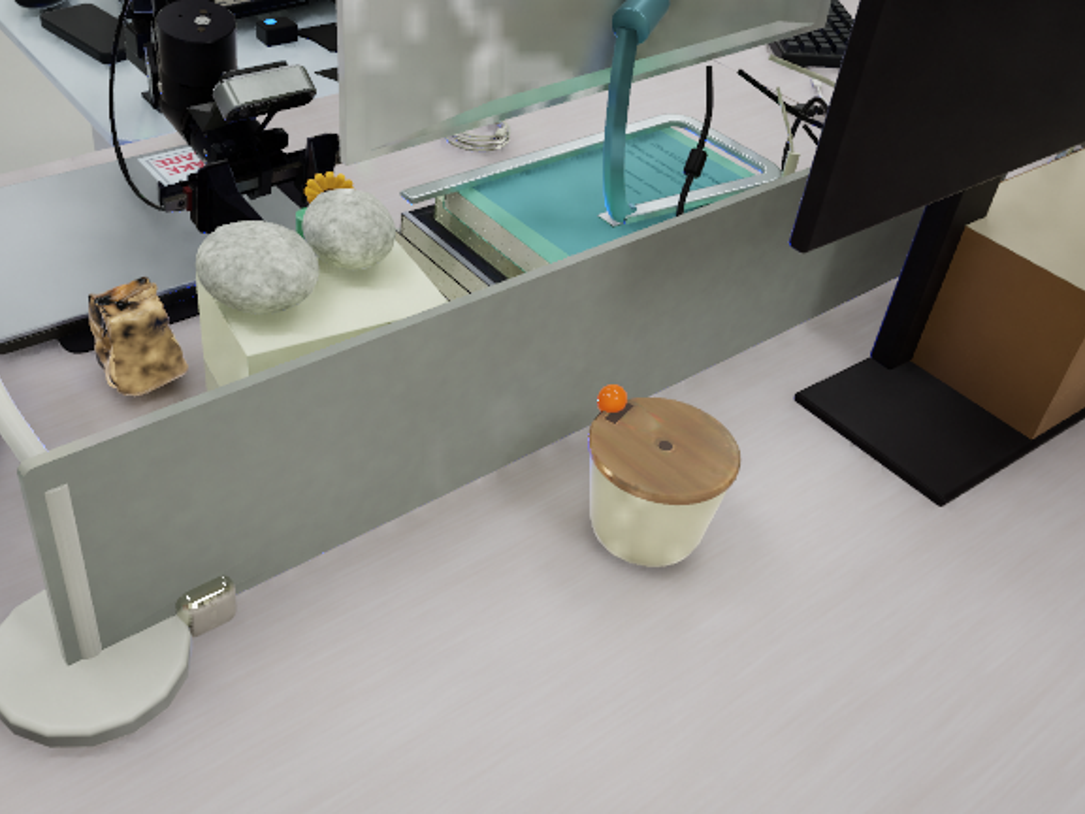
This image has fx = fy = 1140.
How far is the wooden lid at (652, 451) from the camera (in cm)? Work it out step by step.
True span ≈ 10.2 cm
Opposite edges: (590, 451), (740, 451)
Apparent span = 740 - 590 = 150 px
Distance = focal length × true span / apparent span = 1140 × 10.2 / 150 = 77.5 cm
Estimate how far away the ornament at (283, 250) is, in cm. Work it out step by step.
True span ≈ 13.9 cm
Opposite edges: (207, 290), (380, 201)
Apparent span = √((380 - 207)² + (290 - 201)²) = 195 px
Distance = focal length × true span / apparent span = 1140 × 13.9 / 195 = 81.3 cm
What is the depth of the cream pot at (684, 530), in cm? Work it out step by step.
True span ≈ 8.0 cm
Opposite edges: (589, 504), (704, 533)
Apparent span = √((704 - 589)² + (533 - 504)²) = 119 px
Distance = focal length × true span / apparent span = 1140 × 8.0 / 119 = 76.6 cm
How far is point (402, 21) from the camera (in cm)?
77.8
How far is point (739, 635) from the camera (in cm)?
75.0
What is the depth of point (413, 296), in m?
0.81
